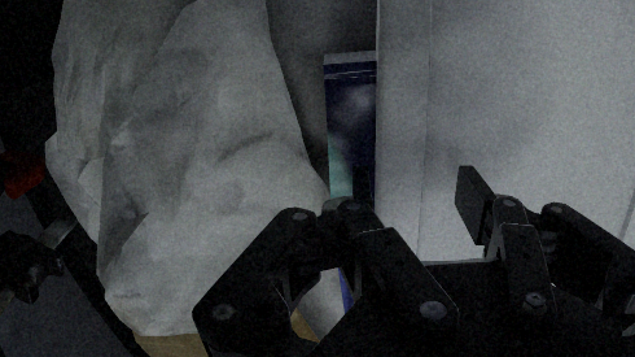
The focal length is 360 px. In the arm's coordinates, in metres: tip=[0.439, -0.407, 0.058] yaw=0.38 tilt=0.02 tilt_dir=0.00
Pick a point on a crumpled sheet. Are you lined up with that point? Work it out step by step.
Crumpled sheet: at (69, 166)
Going straight down, the gripper lands at: (407, 171)
Error right in the picture ≈ -0.250 m
Error up in the picture ≈ -0.014 m
Picture right, in the arm's axes = (cos(yaw), sin(yaw)) = (cos(0.38), sin(0.38)) = (0.929, 0.371)
Picture up, in the arm's axes = (-sin(yaw), cos(yaw)) = (-0.371, 0.929)
Move = error right * picture right + error up * picture up = -0.250 * (0.929, 0.371) + (-0.014) * (-0.371, 0.929) = (-0.227, -0.106) m
Goal = tip + move = (0.439, -0.407) + (-0.227, -0.106) = (0.212, -0.513) m
Length of the move = sqrt((-0.227)^2 + (-0.106)^2) = 0.251 m
Lined up (within 0.02 m)? 0.251 >= 0.02, so no
